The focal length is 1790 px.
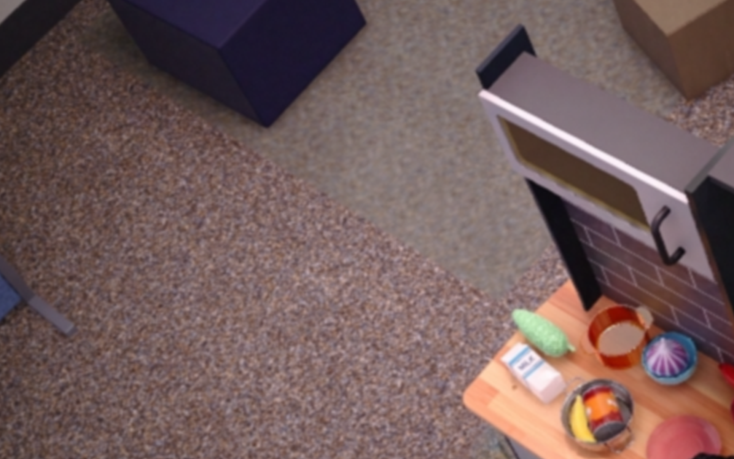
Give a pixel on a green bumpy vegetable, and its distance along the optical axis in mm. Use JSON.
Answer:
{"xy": [535, 324], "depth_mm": 2453}

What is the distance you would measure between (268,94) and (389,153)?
11.57 inches

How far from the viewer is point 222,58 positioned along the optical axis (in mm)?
3499

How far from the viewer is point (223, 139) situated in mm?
3696

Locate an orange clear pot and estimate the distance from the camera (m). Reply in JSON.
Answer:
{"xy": [618, 346], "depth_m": 2.429}

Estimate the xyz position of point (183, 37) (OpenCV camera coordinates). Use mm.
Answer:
(-364, -382, 3568)

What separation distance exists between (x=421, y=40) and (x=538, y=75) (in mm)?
1584

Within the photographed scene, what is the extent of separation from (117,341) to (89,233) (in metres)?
0.299

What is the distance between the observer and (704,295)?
221.3cm

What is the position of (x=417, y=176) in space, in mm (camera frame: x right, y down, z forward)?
(98, -103, 3454)

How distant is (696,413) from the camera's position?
2330 mm

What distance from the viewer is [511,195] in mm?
3346

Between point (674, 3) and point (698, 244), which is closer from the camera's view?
point (698, 244)

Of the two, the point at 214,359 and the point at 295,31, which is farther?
the point at 295,31

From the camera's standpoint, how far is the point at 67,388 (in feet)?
11.309

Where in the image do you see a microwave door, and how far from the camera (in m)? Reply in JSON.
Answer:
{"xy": [537, 147], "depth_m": 2.117}

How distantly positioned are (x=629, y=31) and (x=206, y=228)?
0.920m

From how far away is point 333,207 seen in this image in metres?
3.481

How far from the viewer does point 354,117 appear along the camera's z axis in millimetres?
3605

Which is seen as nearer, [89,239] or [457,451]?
[457,451]
